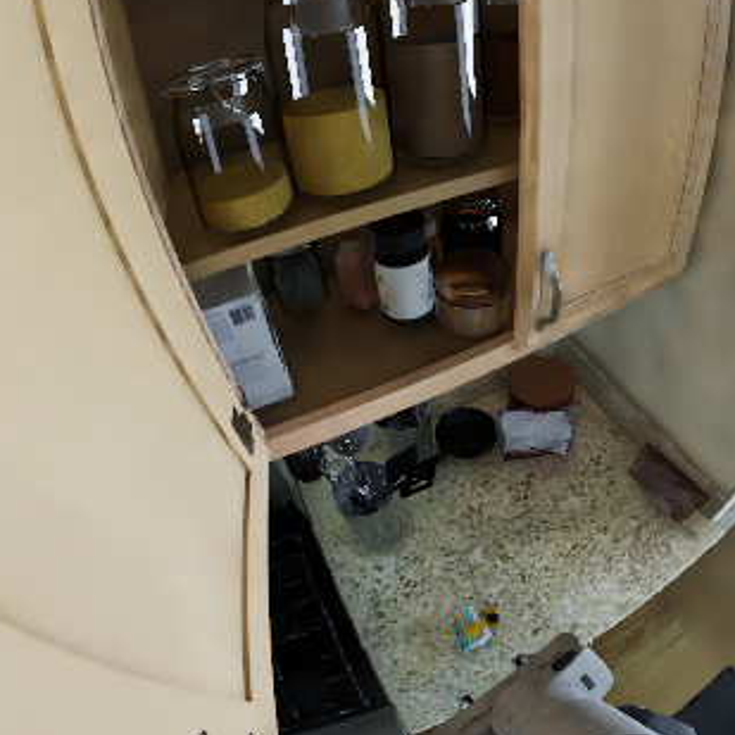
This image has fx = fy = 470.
How far away from the viewer does the small clip-top jar seen at [236, 105] sit? Use mm.
=> 328
Depth check: which is nearer the camera, the round wooden box seen at [484, 284] or the tall clip-top jar seen at [353, 115]?
=> tall clip-top jar
Which sits closer to the camera, the surface at [583, 177] or the surface at [660, 212], in this frame?
=> surface at [583, 177]
Depth check: is the surface at [243, 303] in front of the surface at [181, 662] from the camera's point of view?
=> no
Given the surface at [384, 396] and the surface at [222, 319], return the one closer to the camera.
=> surface at [222, 319]
The small clip-top jar seen at [236, 105] from the round wooden box seen at [484, 284], distance? Use mm.
=> 378
